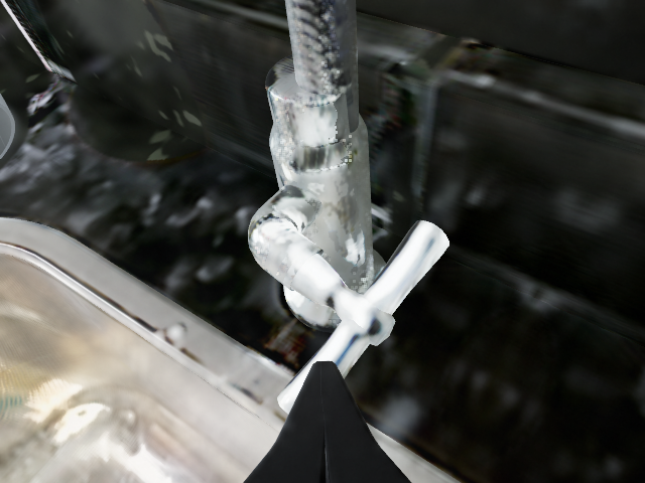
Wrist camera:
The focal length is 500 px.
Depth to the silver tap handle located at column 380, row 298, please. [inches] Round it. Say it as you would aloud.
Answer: Five inches
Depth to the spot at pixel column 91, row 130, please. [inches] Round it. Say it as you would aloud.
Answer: Eleven inches
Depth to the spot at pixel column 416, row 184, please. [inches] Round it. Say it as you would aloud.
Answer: Seven inches
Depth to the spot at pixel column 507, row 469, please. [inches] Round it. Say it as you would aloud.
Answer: Six inches
